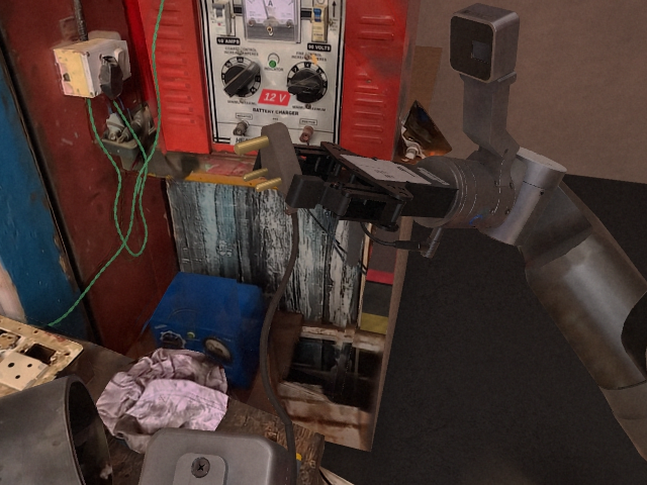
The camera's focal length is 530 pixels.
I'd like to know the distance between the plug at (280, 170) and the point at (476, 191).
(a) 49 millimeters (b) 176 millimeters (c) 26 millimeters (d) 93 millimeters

(b)

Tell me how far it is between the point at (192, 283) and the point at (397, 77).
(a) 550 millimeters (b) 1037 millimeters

(a)

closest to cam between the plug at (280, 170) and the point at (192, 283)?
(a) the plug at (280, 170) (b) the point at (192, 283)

(a)

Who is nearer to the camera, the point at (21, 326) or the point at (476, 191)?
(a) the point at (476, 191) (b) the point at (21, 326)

(a)

